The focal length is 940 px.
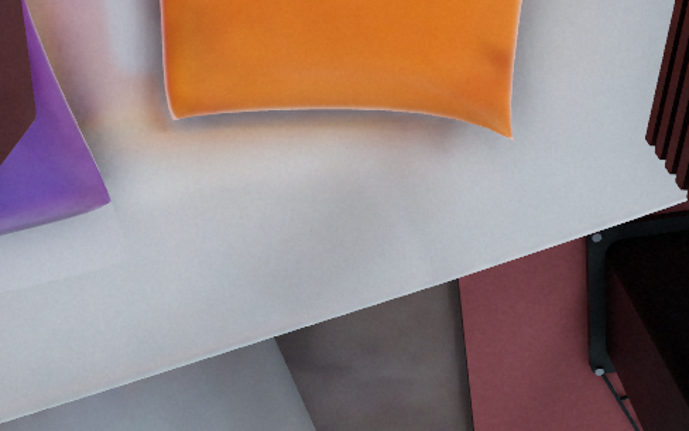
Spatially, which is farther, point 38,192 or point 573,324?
point 573,324

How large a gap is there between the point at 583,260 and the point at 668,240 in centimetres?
8.9

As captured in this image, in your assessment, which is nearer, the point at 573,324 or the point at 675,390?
the point at 675,390

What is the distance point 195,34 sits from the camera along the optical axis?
0.482ft

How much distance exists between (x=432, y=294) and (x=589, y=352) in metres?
0.190

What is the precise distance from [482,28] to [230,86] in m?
0.040

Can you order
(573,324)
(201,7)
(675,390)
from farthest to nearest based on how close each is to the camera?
(573,324) → (675,390) → (201,7)

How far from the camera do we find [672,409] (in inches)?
33.16

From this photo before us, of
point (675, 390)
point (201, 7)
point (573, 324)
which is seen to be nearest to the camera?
point (201, 7)

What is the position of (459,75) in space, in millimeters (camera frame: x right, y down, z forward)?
(18, -22, 151)

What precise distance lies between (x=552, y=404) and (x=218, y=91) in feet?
3.432

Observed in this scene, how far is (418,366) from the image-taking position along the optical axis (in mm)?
1136

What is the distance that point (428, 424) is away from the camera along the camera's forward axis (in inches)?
46.37

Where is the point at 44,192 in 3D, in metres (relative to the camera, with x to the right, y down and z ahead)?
(-0.053, -0.004, 0.162)

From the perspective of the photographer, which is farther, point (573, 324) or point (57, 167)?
point (573, 324)

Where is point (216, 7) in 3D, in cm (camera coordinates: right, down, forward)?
(-2.0, -3.2, 14.4)

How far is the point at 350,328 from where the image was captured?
43.64 inches

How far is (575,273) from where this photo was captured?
1.049m

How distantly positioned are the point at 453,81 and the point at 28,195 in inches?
2.97

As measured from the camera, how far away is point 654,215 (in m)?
1.017

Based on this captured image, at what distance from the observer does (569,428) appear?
1150mm

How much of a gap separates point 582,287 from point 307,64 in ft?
3.127

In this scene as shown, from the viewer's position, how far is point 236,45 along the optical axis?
147 mm
